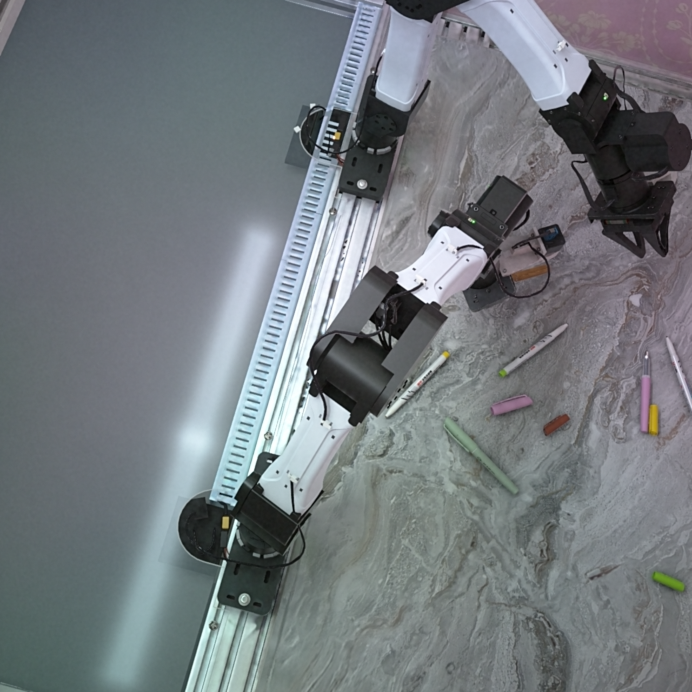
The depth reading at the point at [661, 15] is 157 cm.
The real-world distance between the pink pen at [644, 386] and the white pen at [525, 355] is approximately 17 cm.
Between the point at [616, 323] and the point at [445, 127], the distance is 40 cm.
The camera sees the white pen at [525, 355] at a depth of 143 cm.
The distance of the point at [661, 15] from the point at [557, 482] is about 75 cm.
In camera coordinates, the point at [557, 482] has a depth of 138 cm.
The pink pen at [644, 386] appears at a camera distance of 143 cm.
